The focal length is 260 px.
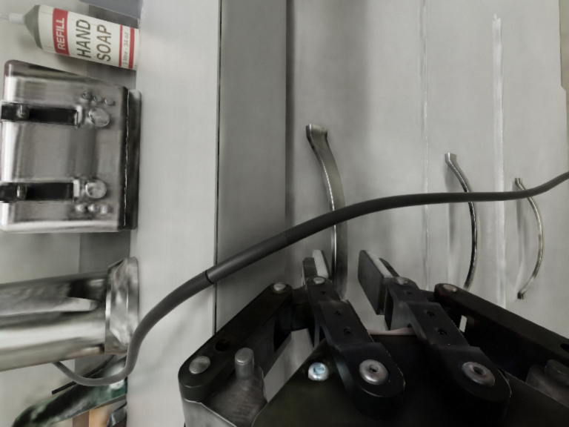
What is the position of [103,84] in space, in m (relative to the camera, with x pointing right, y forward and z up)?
(-0.303, 0.439, 0.216)

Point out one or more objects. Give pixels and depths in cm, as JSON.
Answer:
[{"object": "drawer", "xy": [521, 78], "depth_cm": 43.0}, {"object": "steel toaster", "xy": [96, 156], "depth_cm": 43.2}]

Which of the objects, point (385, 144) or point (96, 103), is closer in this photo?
point (385, 144)

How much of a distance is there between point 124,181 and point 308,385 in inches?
19.23

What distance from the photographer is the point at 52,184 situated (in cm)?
40.0

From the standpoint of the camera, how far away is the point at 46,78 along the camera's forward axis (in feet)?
1.313

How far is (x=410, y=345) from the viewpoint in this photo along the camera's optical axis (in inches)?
3.36

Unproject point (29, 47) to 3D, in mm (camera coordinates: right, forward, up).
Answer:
(-559, 576, 363)

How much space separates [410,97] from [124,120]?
0.449 metres

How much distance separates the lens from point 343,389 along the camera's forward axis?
7.0cm

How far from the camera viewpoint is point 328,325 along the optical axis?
0.282ft

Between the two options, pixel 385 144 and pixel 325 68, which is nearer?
pixel 325 68

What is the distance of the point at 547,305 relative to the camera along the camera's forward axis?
477 millimetres

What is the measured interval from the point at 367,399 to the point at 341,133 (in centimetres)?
18.5

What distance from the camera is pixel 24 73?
1.270 feet

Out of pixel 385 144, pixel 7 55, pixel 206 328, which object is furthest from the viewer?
pixel 7 55

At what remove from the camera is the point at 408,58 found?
263mm

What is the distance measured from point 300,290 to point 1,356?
0.493 metres
